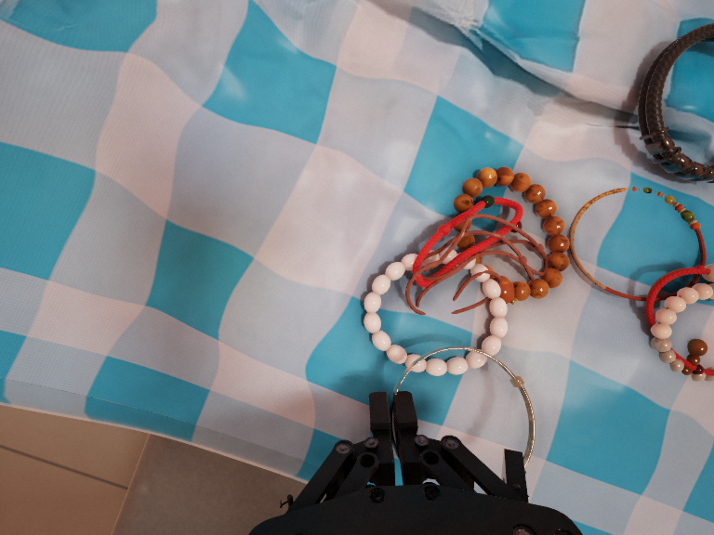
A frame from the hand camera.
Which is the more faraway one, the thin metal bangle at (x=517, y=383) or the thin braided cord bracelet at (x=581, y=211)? The thin braided cord bracelet is further away.
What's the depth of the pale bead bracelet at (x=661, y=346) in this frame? Looks like 7.0 inches.
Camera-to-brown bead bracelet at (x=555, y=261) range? Approximately 7.5 inches.
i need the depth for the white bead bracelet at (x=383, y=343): Maybe 6.9 inches.
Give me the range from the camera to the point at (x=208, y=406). Somewhere near 6.9 inches.
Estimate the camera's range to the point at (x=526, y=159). I'd say 8.0 inches.
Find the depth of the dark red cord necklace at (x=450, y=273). Close to 7.1 inches.
